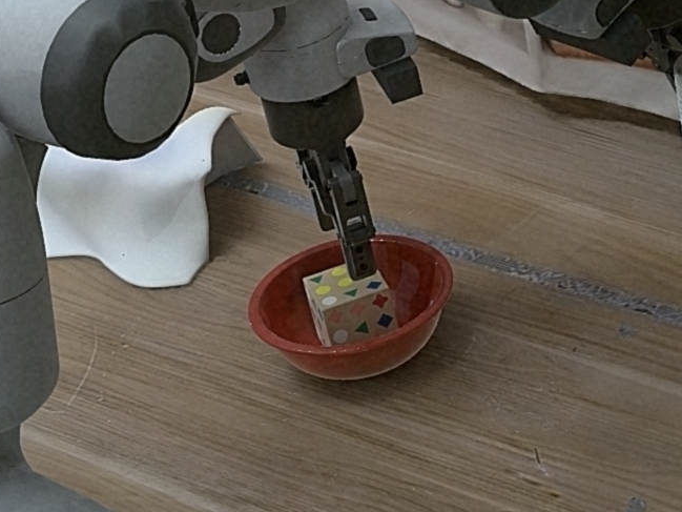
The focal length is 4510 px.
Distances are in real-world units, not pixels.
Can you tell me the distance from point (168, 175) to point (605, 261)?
374mm

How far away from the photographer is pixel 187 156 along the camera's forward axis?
3719 millimetres

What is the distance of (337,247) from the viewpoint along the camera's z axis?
3612 millimetres

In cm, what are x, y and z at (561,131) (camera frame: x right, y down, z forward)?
(18.6, -10.4, 379.5)

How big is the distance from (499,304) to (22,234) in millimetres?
940

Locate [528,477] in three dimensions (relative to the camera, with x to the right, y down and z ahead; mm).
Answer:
(140, 166, 3386)

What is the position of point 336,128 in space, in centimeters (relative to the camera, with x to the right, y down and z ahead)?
(-0.3, -9.7, 343.4)

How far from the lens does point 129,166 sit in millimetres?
3726

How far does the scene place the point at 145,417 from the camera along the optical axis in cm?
355.5

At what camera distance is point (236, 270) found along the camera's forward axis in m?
3.71

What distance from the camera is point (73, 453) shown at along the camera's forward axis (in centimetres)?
353.3

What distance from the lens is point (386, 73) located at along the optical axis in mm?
3419

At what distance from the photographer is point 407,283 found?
11.820 ft

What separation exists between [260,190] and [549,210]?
0.873 feet

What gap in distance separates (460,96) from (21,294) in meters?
1.21

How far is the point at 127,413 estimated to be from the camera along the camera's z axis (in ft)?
11.70
